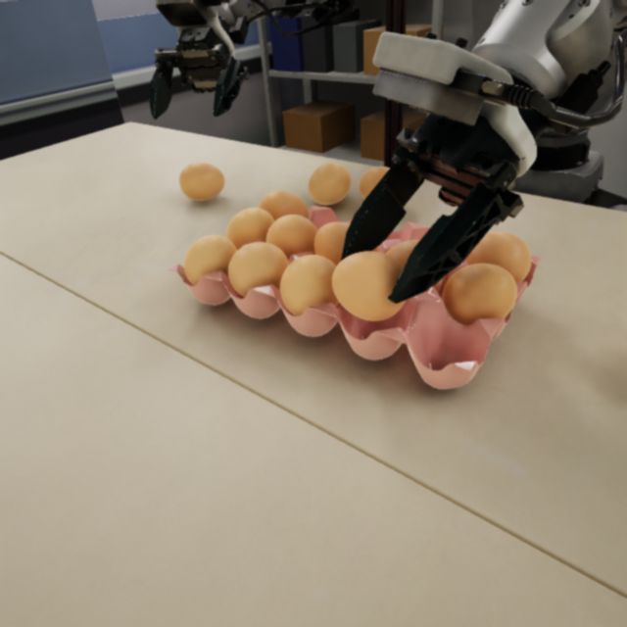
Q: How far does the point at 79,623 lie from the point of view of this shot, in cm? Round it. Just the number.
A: 21
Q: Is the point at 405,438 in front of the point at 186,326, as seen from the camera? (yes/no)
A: yes
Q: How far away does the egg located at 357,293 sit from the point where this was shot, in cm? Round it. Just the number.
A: 29
